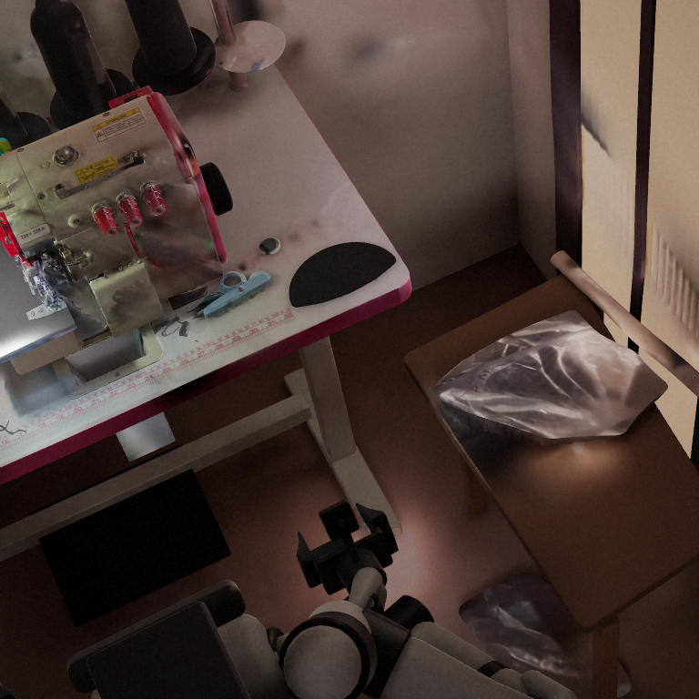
Between the light blue scissors @ (225,293) and pixel (151,526), which is nearer the lens?
The light blue scissors @ (225,293).

how far between the wooden stool @ (561,507) and the light blue scissors @ (225,293)
Give it in m.
0.56 meters.

Work out how far the wooden stool @ (561,507) is from the camera's viewpoint. Give it in m.
2.07 meters.

How much distance separates the camera from the clear plastic bag @ (513,389) (m)?
2.12 meters.

how far away is pixel (156,557) from the camera in this shot
Give it in m.
2.58 meters.

From the camera, how far is pixel (562,374) (m)?
2.12 meters.

depth from camera for pixel (134,199)
Give it in m.
1.83 meters.

What is the distance between the camera and pixel (54,529) (m)?
2.60 meters.

